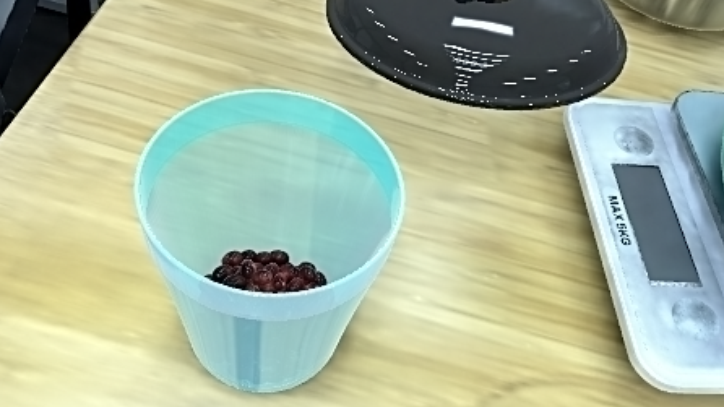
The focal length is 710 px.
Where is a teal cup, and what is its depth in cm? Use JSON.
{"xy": [257, 172], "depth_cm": 24.2}
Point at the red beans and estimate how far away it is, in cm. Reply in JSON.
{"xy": [262, 271], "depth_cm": 25.5}
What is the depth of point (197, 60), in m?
0.339
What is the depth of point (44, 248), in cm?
27.0
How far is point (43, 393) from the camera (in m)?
0.239
